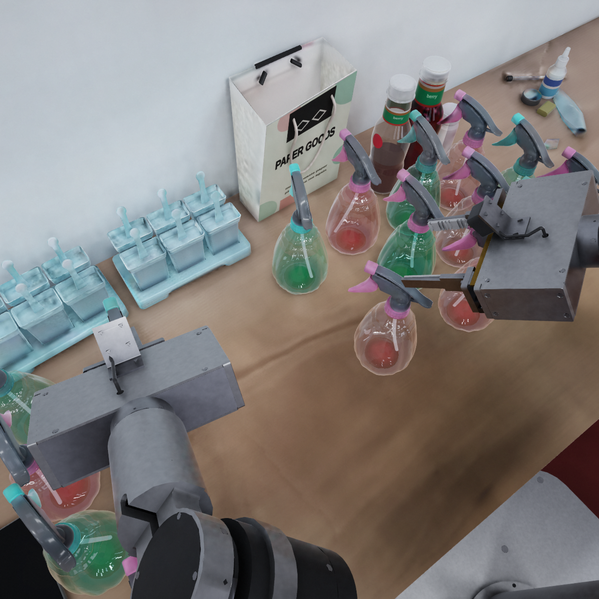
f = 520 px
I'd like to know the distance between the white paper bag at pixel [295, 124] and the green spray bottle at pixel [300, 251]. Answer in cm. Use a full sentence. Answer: distance from the white paper bag at pixel [295, 124] to the green spray bottle at pixel [300, 251] is roughly 17.4 cm
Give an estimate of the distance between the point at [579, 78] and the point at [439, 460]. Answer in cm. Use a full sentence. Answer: As the crow flies, the point at [579, 78] to the point at [439, 460] is 92.0 cm.
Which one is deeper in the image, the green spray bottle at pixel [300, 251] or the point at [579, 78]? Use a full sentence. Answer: Comparing the point at [579, 78] with the green spray bottle at pixel [300, 251], the object at greater depth is the point at [579, 78].
